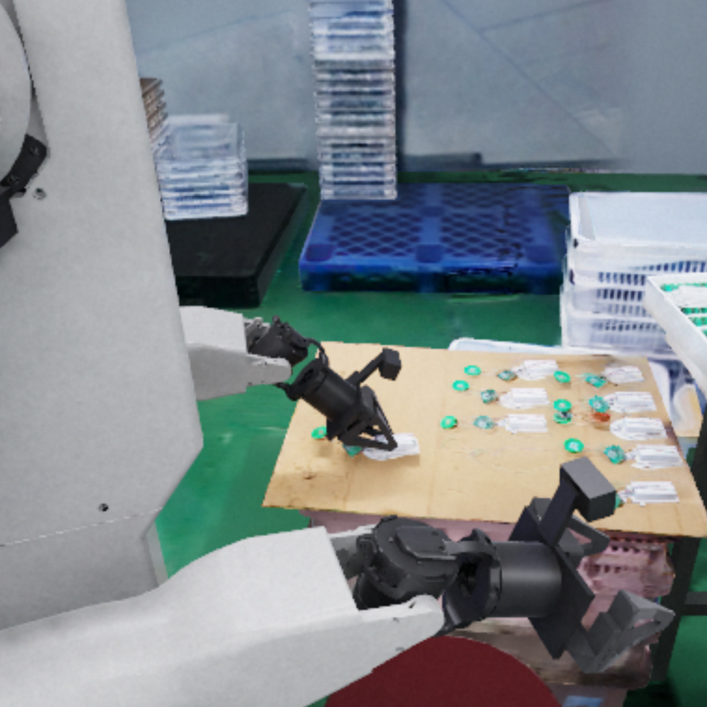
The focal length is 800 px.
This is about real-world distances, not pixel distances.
Question: how far apart the spot at (222,668) and the spot at (120,418)
Answer: 0.208 m

Question: What is the Euclidean distance between the spot at (4,581) and the spot at (27,288)?
Answer: 0.257 m

Question: How far does the spot at (629,332) lie from the point of view of this shot?
Answer: 1.961 m

Question: What depth would a depth sensor at the camera report for the spot at (400,504)?
Answer: 1.059 m

Question: please estimate depth for the spot at (109,437)
Answer: 0.610 m

